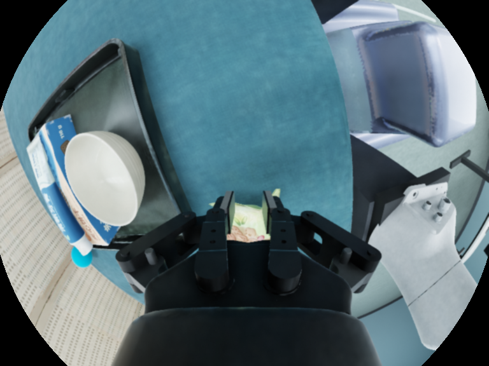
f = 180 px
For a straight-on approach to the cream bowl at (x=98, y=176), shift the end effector 20.8 centimetres left and 1.6 centimetres up.
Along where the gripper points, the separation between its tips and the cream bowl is 3.6 centimetres.
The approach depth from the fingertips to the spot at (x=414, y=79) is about 5.2 centimetres.
